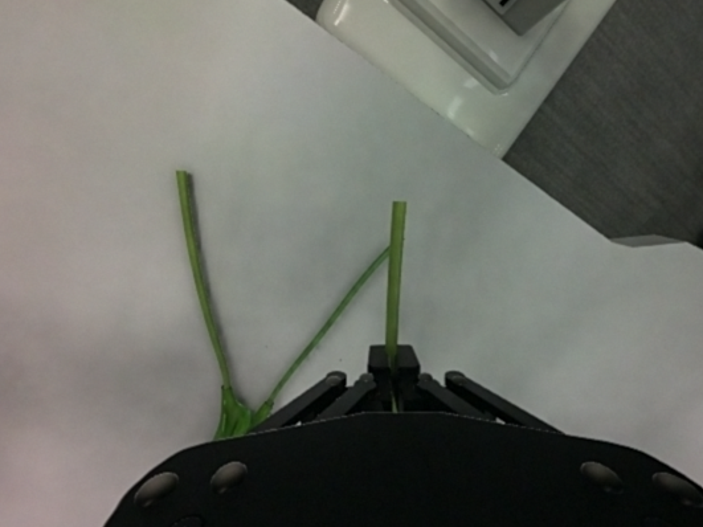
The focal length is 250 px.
* **sensor-to-spot at pixel (614, 211) distance:** 34.4 in
* **the spot at pixel (184, 284) depth (from camera):** 7.9 in
* **distance between the spot at pixel (482, 60) and the spot at pixel (234, 237):** 22.6 in
* **the spot at pixel (184, 284) to the spot at pixel (325, 299) dist:** 4.0 in
* **distance camera to the spot at pixel (72, 506):** 11.6 in
* **est. distance the spot at pixel (546, 139) to the spot at pixel (72, 506):** 50.2 in
* **estimated depth of the spot at pixel (325, 299):** 8.0 in
* **the spot at pixel (234, 237) distance to camera:** 7.4 in
